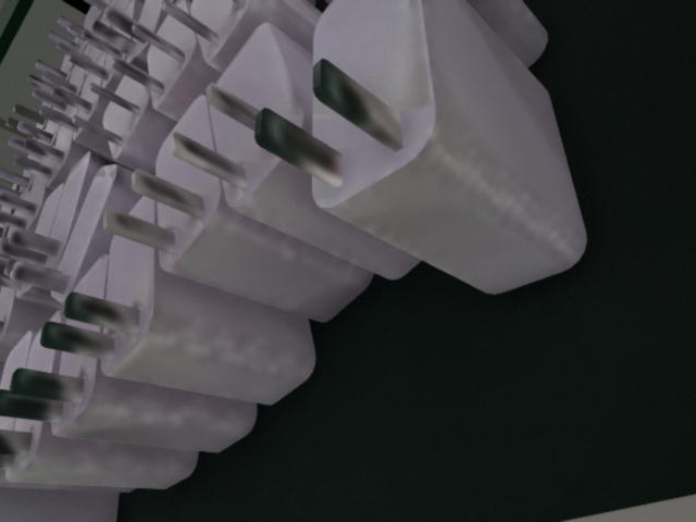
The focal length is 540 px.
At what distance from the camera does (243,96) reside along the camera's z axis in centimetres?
12.7

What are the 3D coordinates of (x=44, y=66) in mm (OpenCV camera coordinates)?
(-177, -113, 313)

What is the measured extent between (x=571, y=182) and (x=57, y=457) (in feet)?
0.510

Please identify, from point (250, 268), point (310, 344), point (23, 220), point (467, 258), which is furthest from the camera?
point (23, 220)

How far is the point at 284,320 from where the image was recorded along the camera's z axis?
0.156 metres

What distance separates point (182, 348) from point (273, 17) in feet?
0.300

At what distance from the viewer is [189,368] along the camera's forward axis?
0.137m

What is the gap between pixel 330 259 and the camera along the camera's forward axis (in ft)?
0.458

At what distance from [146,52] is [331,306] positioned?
0.441ft

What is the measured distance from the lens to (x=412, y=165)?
7.8cm

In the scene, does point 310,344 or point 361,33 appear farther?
point 310,344

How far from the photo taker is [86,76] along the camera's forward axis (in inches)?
11.17

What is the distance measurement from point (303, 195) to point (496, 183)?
42 mm

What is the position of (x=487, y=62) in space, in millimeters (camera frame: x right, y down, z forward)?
(26, -37, 102)

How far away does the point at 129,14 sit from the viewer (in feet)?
0.817

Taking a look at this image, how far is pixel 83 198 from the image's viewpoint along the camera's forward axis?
0.210m

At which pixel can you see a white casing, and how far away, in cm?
[463, 185], 8.4 cm

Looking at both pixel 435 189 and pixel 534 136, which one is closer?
pixel 435 189
